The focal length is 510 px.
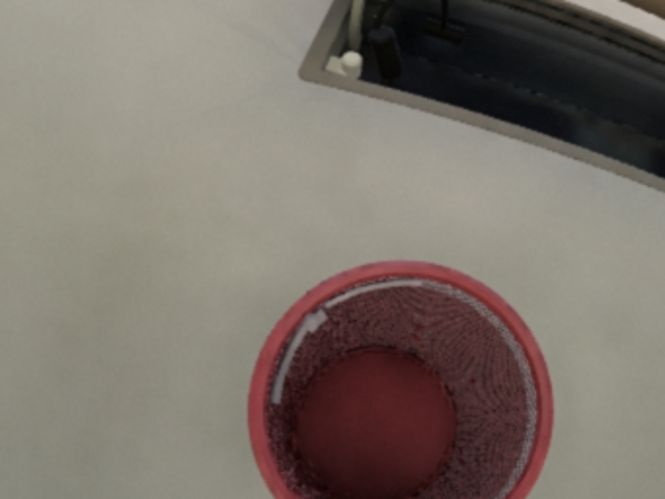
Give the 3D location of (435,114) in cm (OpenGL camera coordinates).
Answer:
(6.3, 8.2, -30.0)

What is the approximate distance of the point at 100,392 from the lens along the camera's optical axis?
23.5 centimetres

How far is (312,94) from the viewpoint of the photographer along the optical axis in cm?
30.6

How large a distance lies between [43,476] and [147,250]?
13.4 cm

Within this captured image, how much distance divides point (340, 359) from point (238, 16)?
24.6 cm

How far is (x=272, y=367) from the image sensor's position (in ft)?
0.48

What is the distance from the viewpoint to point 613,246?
26.9cm

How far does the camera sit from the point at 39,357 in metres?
0.24

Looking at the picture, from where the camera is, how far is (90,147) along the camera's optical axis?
0.29 meters

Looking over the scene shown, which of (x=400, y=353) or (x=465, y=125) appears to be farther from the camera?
(x=465, y=125)

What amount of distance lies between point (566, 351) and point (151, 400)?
212mm

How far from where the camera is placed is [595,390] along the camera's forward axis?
0.24m

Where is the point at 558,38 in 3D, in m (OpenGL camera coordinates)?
(0.176, 0.164, -0.350)

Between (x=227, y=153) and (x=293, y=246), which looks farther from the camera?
(x=227, y=153)

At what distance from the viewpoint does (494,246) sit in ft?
0.88

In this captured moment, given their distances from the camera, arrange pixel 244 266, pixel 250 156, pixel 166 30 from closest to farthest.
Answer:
1. pixel 244 266
2. pixel 250 156
3. pixel 166 30

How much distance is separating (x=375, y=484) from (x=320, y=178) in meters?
0.16
